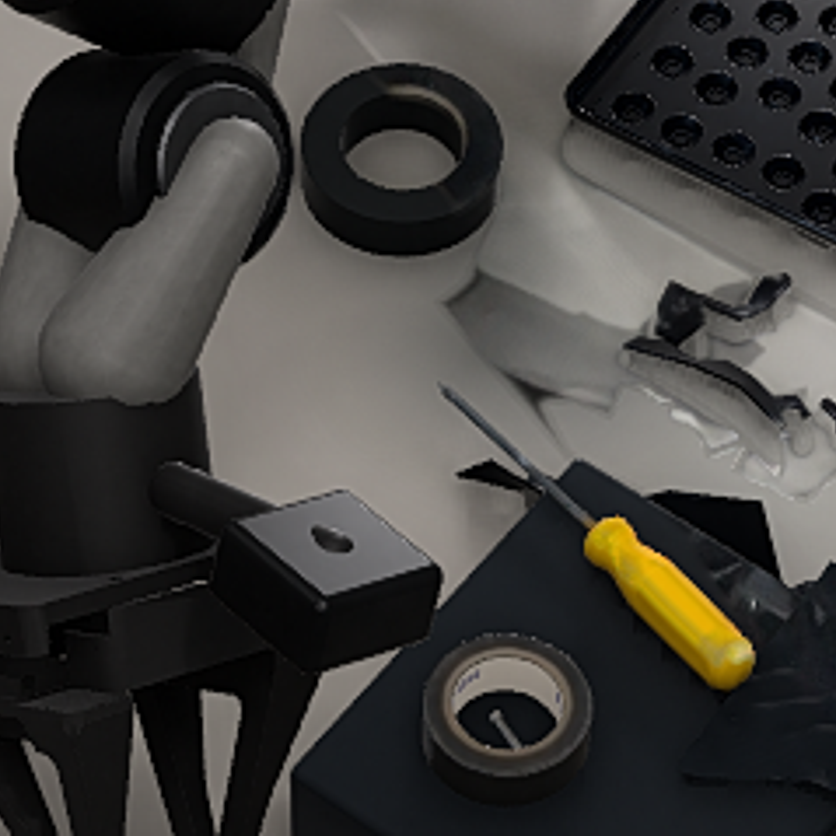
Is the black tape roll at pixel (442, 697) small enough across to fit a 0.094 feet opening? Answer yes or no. no
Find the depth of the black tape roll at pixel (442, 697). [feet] 5.1
